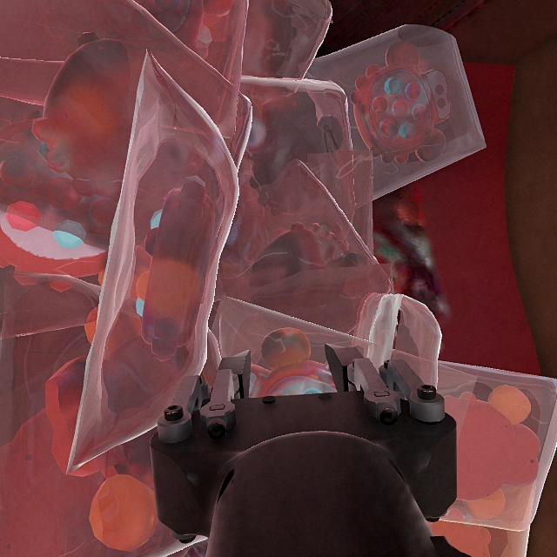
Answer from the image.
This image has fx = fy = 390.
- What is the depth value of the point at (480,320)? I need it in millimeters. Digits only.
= 361
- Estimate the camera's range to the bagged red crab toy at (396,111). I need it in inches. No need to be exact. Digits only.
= 14
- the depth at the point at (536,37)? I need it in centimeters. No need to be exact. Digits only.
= 36
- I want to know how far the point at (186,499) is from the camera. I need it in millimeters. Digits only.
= 105
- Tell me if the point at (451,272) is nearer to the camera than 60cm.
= Yes
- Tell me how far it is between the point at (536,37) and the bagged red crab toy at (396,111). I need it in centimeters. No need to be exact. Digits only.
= 15
